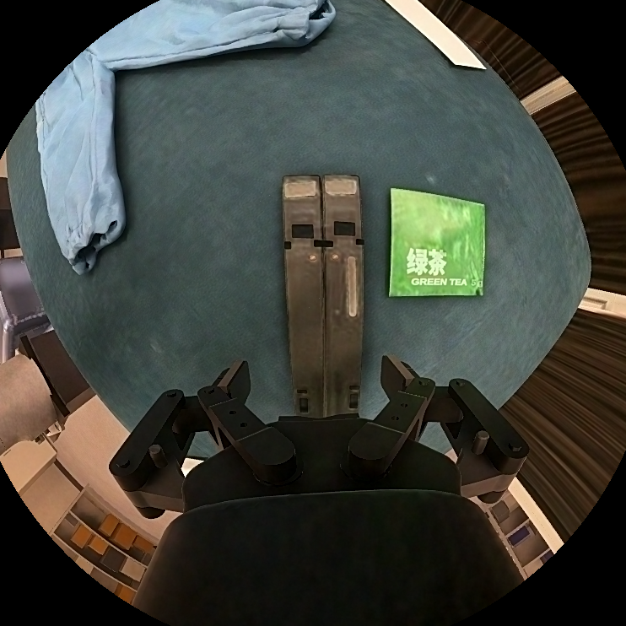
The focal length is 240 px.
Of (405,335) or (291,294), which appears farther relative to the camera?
(405,335)

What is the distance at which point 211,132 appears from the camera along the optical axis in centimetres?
15.4

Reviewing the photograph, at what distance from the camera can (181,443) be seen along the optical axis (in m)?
0.086

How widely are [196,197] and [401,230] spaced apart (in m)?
0.171

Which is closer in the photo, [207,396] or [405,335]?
[207,396]

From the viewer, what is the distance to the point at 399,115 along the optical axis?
0.152m

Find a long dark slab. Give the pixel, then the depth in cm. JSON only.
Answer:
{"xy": [320, 391], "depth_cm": 19.1}

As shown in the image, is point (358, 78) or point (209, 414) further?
point (358, 78)

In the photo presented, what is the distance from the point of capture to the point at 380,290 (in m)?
0.189

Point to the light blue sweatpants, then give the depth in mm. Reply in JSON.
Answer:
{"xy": [89, 167], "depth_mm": 128}

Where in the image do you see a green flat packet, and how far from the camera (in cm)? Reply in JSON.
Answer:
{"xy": [439, 223], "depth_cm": 16.6}

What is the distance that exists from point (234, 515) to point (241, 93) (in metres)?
0.265

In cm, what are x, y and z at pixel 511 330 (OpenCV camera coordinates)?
(22.2, 2.0, 20.0)

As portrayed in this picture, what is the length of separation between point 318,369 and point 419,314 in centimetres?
10.0

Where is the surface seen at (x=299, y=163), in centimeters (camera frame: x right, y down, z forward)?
(-1.1, -12.0, 16.5)

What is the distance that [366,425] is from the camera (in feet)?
0.213

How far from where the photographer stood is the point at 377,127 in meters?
0.156

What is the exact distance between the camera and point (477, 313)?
195mm

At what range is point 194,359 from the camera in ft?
0.662

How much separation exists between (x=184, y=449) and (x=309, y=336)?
119mm
